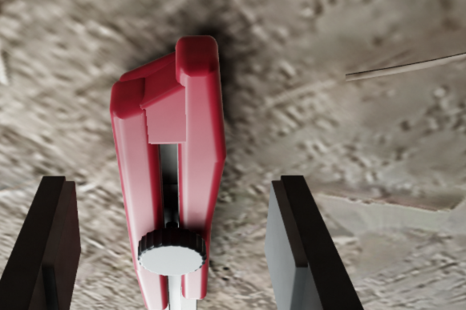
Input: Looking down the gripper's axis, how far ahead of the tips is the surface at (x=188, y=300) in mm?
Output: Looks like 49mm.
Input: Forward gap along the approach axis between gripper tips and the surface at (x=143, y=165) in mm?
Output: About 8mm.
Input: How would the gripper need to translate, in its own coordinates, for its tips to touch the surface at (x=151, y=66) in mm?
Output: 6mm to the left, 46mm up and 8mm forward, gripper frame.
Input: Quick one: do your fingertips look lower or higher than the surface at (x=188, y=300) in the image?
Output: The fingertips are higher in the image.
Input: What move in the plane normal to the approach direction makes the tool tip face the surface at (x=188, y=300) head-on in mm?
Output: Move 8mm to the right and 85mm down to align with the surface at (x=188, y=300).
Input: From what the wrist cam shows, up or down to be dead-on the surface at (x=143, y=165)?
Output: Up, in the image.
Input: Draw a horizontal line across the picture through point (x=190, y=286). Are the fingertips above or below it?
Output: The fingertips appear above point (x=190, y=286) in the picture.
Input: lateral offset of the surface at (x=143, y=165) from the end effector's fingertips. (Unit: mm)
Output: From here, 9mm to the left.
